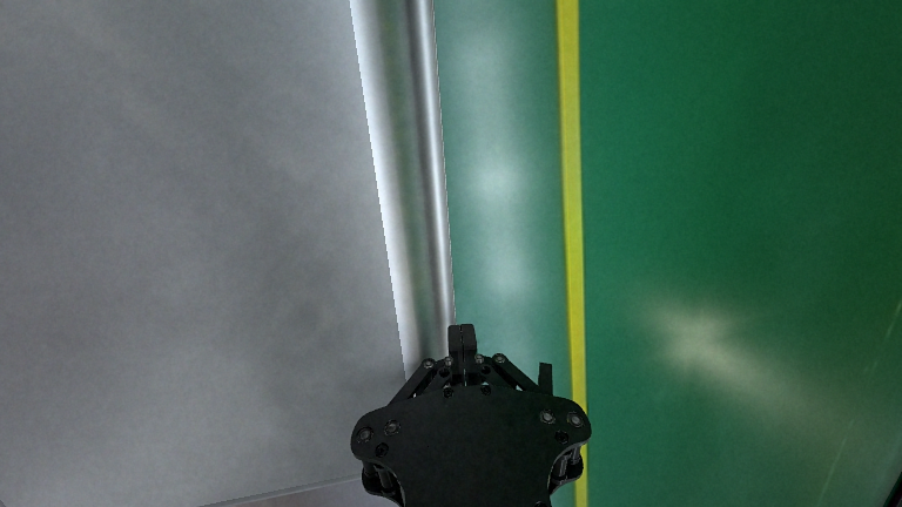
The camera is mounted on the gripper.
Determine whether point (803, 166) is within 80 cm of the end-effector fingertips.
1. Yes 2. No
1.
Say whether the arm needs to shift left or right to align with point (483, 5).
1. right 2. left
1.
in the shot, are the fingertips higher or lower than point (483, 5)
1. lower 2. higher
1.
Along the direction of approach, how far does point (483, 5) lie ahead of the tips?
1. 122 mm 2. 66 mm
1.
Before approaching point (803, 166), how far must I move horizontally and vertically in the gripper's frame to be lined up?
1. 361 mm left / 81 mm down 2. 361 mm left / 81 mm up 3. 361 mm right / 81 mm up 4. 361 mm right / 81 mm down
3.
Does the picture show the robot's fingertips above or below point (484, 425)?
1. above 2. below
1.
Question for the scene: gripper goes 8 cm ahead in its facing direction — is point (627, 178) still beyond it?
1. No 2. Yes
2.
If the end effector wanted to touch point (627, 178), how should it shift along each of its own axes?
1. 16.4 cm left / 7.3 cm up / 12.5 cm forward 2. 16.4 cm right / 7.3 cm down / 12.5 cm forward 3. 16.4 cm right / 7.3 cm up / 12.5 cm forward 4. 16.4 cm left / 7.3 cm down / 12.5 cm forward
3.
